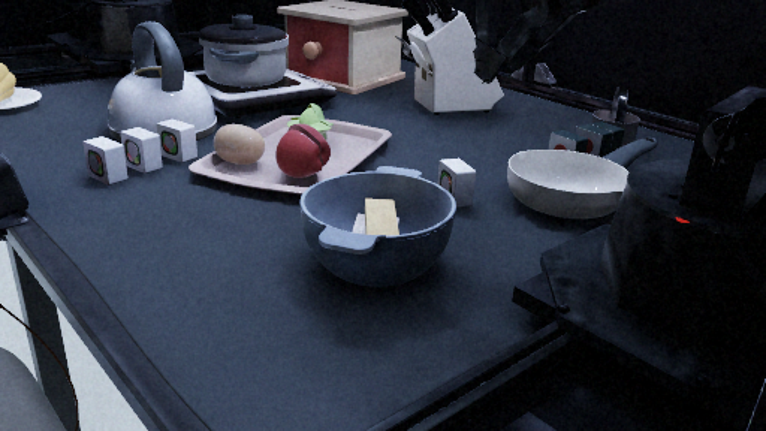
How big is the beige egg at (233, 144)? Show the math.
True size ~ 5.2 cm
Edges: (214, 144), (264, 144)
Size in pixels = 264 - 214 = 50 px
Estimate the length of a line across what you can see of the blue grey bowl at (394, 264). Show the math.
True size ~ 11.6 cm
Edges: (306, 242), (454, 212)
Size in pixels = sqrt((454 - 306)**2 + (242 - 212)**2) = 151 px
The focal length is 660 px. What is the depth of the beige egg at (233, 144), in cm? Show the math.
Distance from the camera = focal length * true size / size in pixels = 660 * 5.2 / 50 = 68.6 cm
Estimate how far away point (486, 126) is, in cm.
86.0
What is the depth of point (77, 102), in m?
0.87
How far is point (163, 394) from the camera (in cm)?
37.3
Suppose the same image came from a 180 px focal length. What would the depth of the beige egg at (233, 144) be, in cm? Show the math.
Distance from the camera = focal length * true size / size in pixels = 180 * 5.2 / 50 = 18.7 cm
